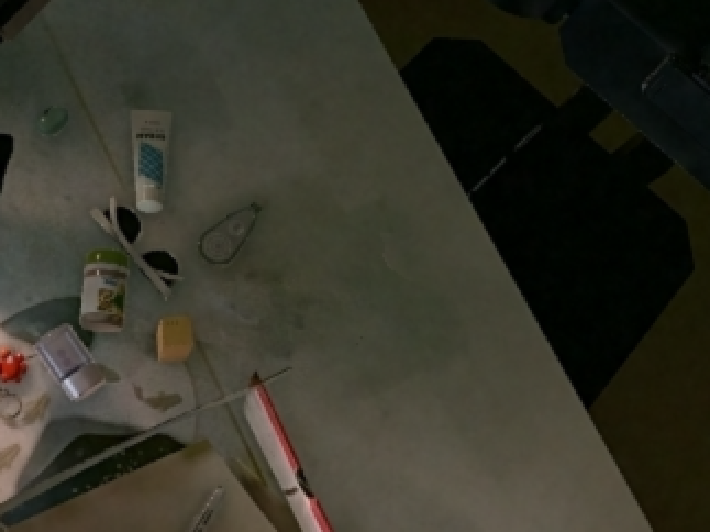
The range offset of the surface at (605,348) beyond the toothpick jar at pixel (111,311) is 735 millimeters.
From where the picture was taken, the white sunglasses at pixel (163,269) are about 1051 millimeters away.
The picture puts the surface at (231,526) at a depth of 1001 millimeters.
Depth-wise, the surface at (667,284) exceeds the surface at (662,56) by 888 millimeters.
